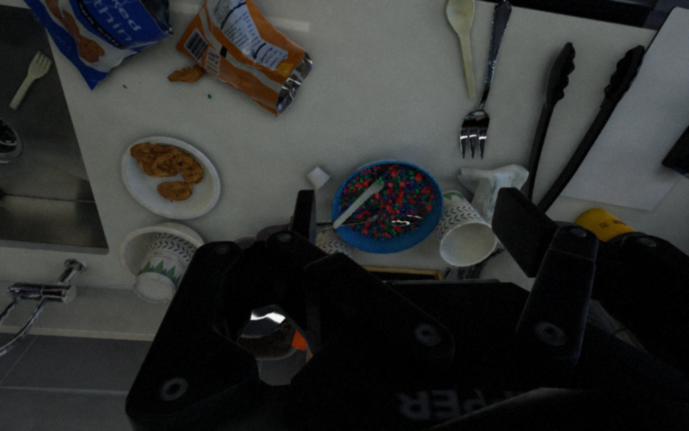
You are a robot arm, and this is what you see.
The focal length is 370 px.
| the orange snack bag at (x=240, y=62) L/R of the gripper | left |
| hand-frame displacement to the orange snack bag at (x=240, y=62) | left: 140 millimeters, then up: 28 millimeters, then forward: 318 millimeters |
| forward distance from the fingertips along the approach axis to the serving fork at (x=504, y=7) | 383 millimeters |
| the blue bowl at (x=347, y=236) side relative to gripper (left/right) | left |
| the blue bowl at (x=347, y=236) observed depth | 611 millimeters |
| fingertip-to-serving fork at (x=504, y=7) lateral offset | right: 192 millimeters |
